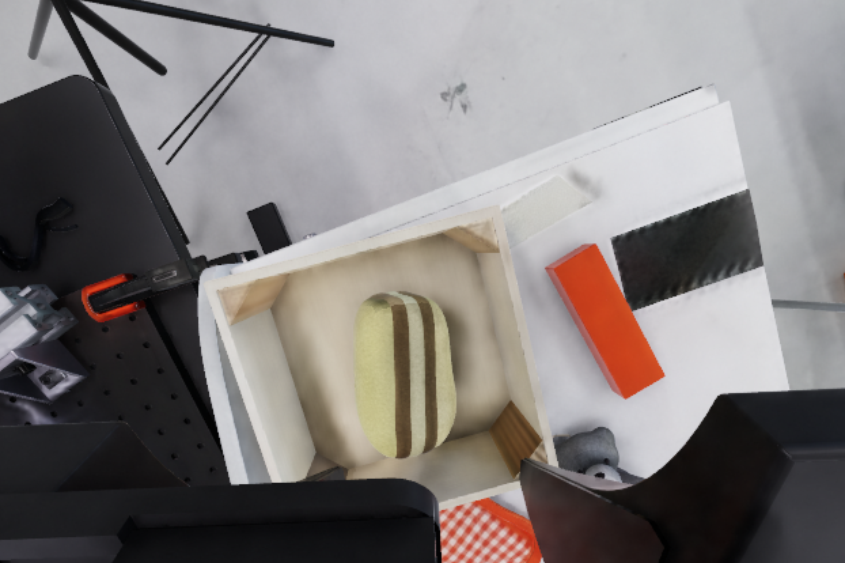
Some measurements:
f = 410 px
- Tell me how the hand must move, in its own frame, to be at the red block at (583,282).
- Right 0.09 m, up 0.03 m, forward 0.10 m
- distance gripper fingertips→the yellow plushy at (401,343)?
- Around 0.06 m
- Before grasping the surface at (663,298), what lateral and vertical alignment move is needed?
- Right 0.14 m, up 0.02 m
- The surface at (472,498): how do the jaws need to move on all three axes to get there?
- Right 0.02 m, down 0.04 m, forward 0.02 m
